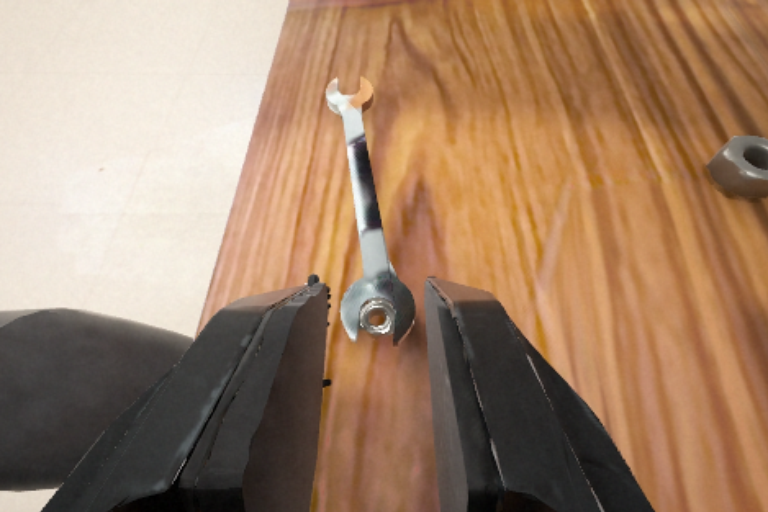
What's the remaining forward stroke to the large nut at pixel <749, 167>? Answer in a sentence.
I'd say 3.8 centimetres.

if the hand moves 2 centimetres straight ahead, does it still fall short of the nut at pixel <375, 308>
True or false?
False

Forward gap along the tool axis between gripper tips and the spot at <140, 324>? Tell me briefly.
Roughly 12.7 centimetres.

